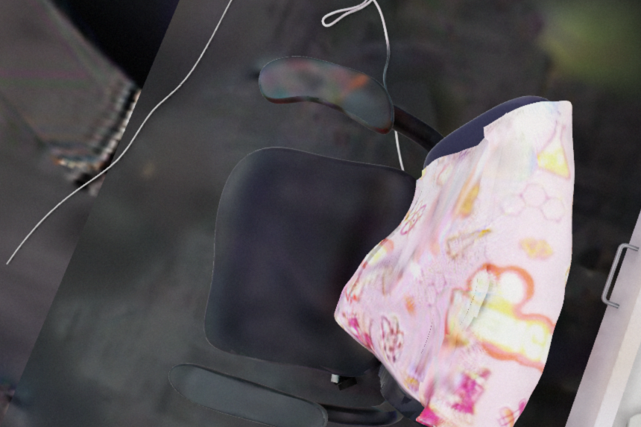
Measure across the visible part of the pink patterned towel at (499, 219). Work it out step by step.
True size ≈ 40.5 cm
Edge pixels: (410, 394), (560, 101)
Size in the image = sqrt((560 - 410)^2 + (394 - 101)^2) = 329 px
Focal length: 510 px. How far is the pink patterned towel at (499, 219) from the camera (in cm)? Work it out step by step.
Depth = focal length * true size / size in the image = 510 * 40.5 / 329 = 62.8 cm
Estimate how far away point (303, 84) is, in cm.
101.4
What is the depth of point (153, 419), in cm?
172.4
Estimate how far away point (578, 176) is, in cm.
160.3
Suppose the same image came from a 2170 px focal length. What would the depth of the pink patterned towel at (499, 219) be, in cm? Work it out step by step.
Depth = focal length * true size / size in the image = 2170 * 40.5 / 329 = 267.1 cm
